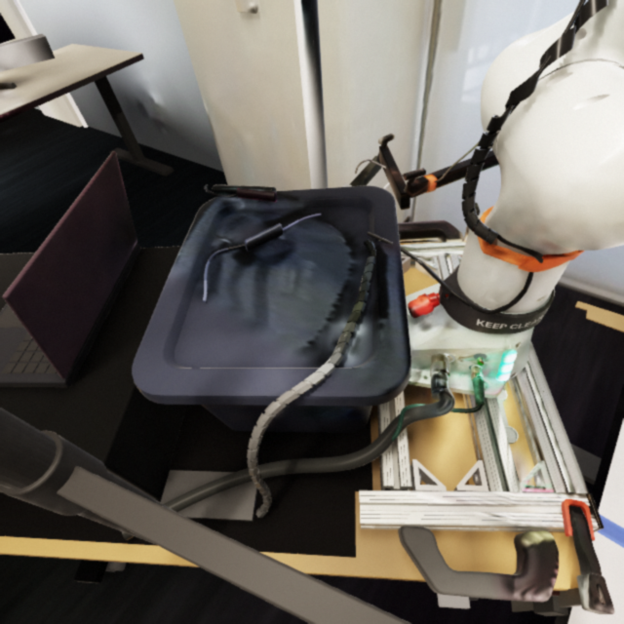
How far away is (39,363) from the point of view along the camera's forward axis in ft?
1.668

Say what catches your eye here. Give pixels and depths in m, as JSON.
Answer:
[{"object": "slim dark cylinder", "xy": [246, 191], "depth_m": 0.616}, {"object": "laptop", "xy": [58, 311], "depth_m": 0.444}]

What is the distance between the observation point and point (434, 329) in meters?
0.518

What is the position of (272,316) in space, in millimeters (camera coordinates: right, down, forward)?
(-50, 6, 479)

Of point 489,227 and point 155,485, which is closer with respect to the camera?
point 489,227

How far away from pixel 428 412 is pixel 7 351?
0.578 m

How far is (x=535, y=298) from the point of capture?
1.428 ft

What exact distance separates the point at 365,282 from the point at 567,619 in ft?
1.520

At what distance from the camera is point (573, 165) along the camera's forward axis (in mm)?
257

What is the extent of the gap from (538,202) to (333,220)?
335mm

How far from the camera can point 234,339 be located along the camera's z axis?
0.462 meters

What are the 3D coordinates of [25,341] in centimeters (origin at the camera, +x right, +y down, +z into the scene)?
(-40.3, 4.2, 53.6)

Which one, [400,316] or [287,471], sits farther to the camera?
[287,471]

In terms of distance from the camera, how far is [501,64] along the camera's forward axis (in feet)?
1.200

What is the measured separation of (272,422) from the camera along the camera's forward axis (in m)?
0.546

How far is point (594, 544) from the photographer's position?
19.22 inches

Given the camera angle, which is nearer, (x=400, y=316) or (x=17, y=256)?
(x=400, y=316)

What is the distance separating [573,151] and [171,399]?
0.419 m
